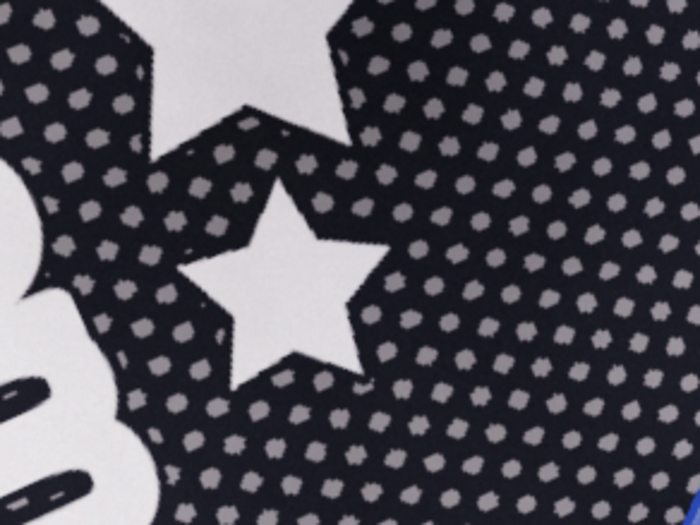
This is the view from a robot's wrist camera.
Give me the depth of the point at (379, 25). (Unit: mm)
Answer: The depth is 249 mm.
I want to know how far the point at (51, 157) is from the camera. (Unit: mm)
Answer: Around 241 mm.
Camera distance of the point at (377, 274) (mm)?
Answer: Estimated at 250 mm.
